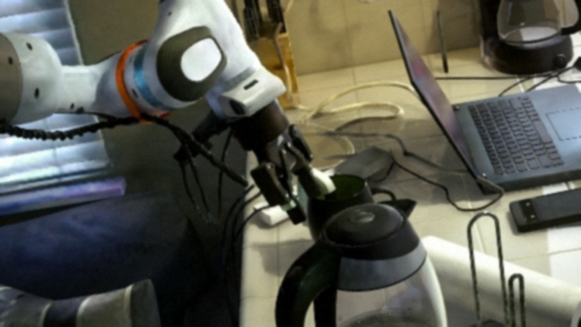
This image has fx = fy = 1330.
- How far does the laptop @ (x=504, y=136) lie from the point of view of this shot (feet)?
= 7.3
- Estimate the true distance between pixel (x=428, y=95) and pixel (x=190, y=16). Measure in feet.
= 1.6
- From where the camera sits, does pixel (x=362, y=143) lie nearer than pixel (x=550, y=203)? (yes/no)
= no
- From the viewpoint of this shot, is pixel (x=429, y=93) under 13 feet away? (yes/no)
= yes
